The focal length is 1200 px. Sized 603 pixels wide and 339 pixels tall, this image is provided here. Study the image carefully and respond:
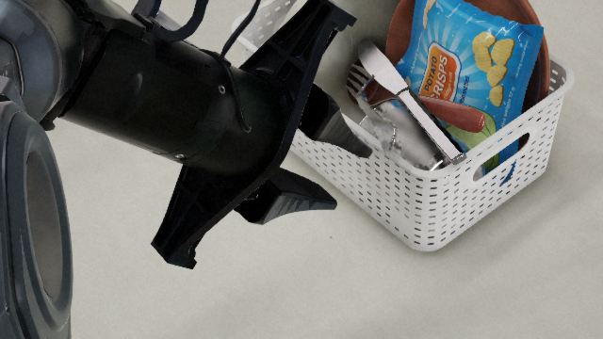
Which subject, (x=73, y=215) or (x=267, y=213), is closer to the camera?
(x=267, y=213)

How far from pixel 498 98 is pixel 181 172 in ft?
0.865

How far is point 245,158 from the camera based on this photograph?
2.019 ft

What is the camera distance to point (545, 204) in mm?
856

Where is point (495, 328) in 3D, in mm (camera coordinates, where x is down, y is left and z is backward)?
(104, -126, -786)

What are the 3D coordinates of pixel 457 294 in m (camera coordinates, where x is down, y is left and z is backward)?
(0.084, -0.105, -0.807)

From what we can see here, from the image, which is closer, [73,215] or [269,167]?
[269,167]

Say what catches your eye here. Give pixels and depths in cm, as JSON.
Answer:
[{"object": "silver metal fork", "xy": [383, 125], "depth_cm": 77.3}, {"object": "brown wooden spoon", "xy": [444, 108], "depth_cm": 81.4}, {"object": "white basket", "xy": [317, 152], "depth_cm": 87.0}, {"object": "silver metal knife", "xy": [444, 140], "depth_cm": 77.9}]

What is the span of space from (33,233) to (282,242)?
56.8 centimetres

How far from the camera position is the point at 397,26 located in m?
0.900

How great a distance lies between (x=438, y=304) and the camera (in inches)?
31.59

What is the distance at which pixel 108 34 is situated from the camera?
1.787ft

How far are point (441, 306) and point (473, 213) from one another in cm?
7.4

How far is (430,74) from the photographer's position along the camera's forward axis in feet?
2.807

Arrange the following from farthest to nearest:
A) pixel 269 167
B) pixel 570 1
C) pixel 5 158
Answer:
pixel 570 1
pixel 269 167
pixel 5 158

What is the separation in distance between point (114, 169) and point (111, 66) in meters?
0.378

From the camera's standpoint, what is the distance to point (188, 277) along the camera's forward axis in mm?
833

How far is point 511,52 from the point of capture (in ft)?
2.644
